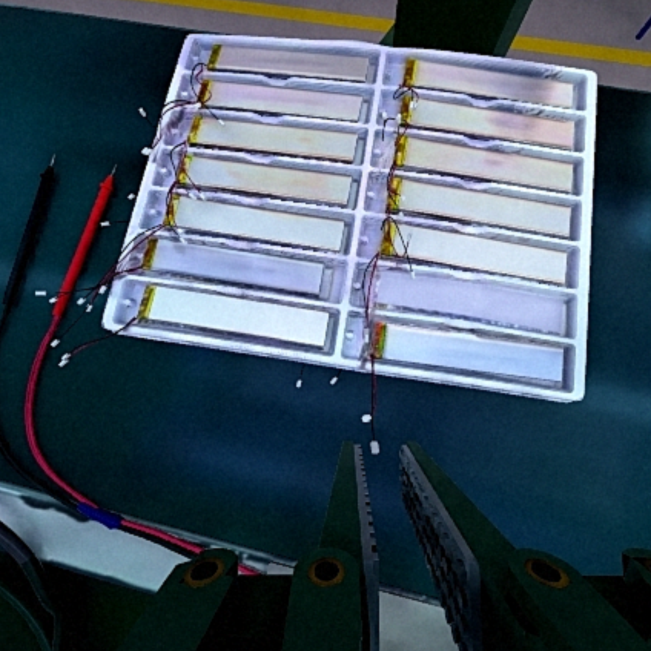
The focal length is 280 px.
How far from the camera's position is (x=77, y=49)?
264mm

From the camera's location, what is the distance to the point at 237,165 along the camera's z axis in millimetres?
207

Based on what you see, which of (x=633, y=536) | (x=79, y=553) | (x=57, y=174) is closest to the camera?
(x=633, y=536)

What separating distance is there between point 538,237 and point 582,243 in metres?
0.031

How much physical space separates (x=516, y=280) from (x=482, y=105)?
0.446 ft

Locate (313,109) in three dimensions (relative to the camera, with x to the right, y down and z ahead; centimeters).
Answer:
(-0.7, -16.2, 20.6)

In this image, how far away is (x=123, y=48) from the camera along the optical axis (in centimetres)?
25.8

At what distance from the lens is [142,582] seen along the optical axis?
204 mm

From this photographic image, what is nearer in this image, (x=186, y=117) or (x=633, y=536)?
(x=633, y=536)

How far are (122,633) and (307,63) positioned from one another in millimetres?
438

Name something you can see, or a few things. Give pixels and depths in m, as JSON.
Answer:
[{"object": "white plastic cell tray", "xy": [346, 347], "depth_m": 0.188}]

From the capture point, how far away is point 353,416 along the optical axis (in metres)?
0.199

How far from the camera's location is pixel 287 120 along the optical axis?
206mm

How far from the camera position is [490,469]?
0.184 m

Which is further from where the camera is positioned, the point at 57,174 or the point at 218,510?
the point at 57,174

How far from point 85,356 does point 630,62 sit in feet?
5.950

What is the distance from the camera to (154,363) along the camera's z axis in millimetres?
221

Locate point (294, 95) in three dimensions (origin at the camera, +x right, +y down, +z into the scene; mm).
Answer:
(-22, -174, 210)
